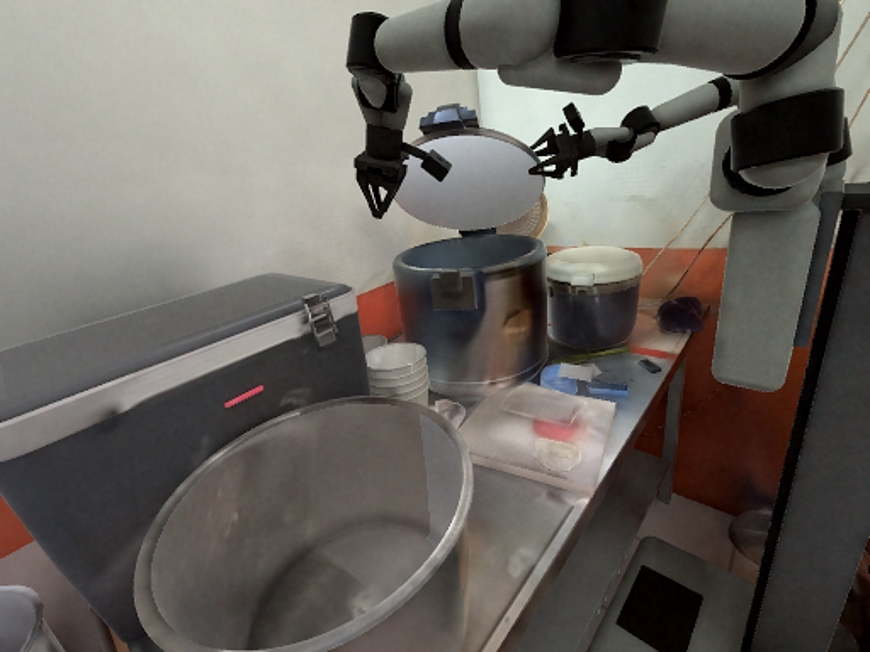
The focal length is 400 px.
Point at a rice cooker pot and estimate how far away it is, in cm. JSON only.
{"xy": [583, 306], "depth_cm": 103.5}
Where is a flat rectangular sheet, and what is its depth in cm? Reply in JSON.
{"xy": [547, 401], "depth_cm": 85.0}
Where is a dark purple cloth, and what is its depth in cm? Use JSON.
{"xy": [678, 321], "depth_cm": 111.3}
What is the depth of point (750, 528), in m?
1.327
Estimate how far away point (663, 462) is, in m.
1.460
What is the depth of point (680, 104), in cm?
83.2
